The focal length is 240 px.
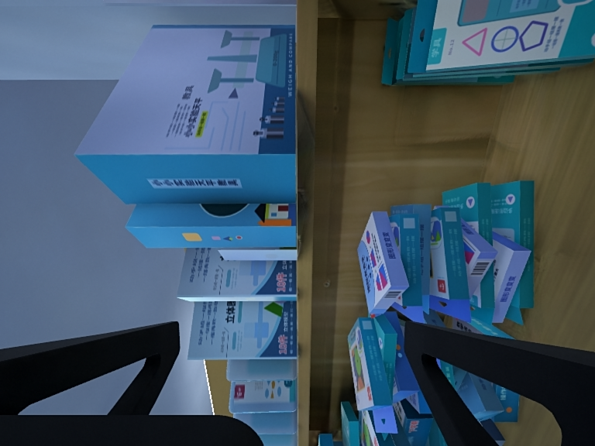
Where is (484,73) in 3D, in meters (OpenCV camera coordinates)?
(0.236, -0.189, 0.301)

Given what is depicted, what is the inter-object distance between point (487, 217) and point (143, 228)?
451mm

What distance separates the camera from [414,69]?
30.2cm

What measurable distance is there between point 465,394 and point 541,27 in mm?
473

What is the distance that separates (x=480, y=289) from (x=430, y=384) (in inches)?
12.28

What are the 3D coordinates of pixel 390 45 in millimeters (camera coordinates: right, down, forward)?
(133, -253, 340)

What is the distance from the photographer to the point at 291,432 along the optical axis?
19.39 inches

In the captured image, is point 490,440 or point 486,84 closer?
point 490,440

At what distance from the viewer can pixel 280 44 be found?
13.44 inches

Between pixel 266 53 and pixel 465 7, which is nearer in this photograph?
pixel 465 7

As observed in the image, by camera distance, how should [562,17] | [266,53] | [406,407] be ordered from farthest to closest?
[406,407]
[266,53]
[562,17]

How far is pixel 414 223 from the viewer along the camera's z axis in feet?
1.030

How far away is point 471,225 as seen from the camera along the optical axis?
0.339 metres

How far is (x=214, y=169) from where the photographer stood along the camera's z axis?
25.5 centimetres

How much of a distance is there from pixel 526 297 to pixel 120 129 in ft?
1.760

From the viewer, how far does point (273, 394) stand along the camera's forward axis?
0.479 m

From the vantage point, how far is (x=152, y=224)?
0.295m
